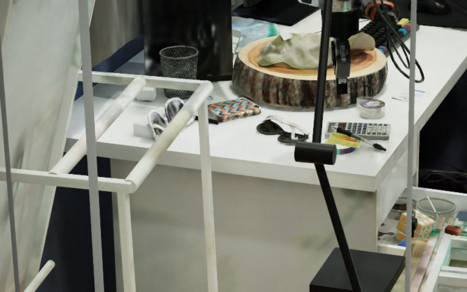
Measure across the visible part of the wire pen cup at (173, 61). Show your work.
True size ≈ 8.0 cm
Endpoints: (160, 61), (196, 63)
Size in the image = √((196 - 160)² + (63 - 61)²) = 36 px
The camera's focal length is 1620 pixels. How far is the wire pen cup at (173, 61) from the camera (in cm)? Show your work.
Distance from the camera = focal length · true size / size in the image = 1620 · 8.0 / 36 = 360.0 cm
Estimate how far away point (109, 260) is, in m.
3.899
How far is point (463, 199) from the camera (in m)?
3.547
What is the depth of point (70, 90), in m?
2.943
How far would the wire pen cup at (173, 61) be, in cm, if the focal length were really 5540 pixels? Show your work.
Distance from the camera = focal length · true size / size in the image = 5540 · 8.0 / 36 = 1231.1 cm
